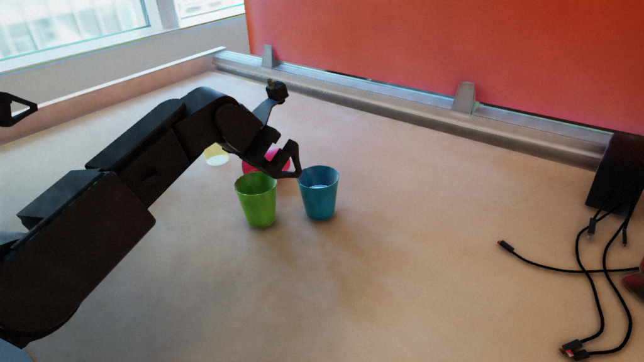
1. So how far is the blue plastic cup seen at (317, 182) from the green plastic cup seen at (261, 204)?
127mm
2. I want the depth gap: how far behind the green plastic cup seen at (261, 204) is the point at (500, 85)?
232mm
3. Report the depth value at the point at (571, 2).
814mm
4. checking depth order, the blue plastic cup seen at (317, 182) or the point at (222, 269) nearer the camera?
The point at (222, 269)
